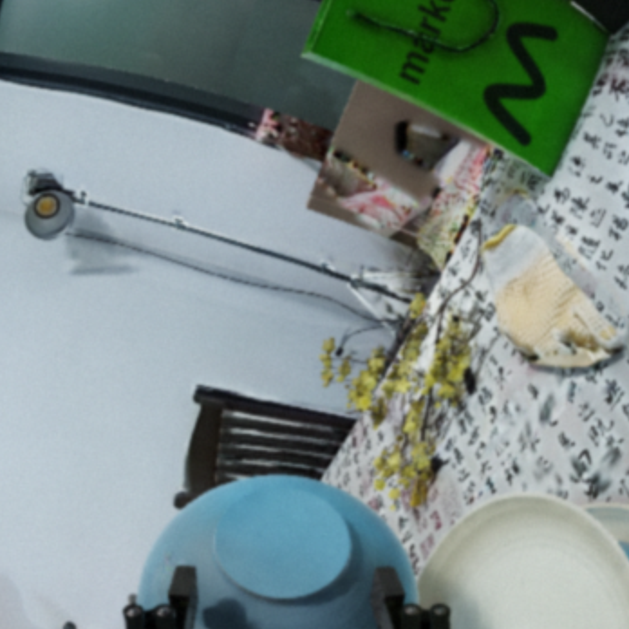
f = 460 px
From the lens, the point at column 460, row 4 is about 0.344 m away.
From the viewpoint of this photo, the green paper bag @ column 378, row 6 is 0.343 m away.
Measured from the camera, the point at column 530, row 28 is 0.355 m away.
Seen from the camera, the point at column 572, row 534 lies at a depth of 0.198 m.
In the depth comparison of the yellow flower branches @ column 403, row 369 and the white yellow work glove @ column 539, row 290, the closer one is the white yellow work glove.
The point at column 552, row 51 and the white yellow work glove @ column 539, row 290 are 0.240 m apart.
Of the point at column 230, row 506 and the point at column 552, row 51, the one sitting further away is the point at column 552, row 51.
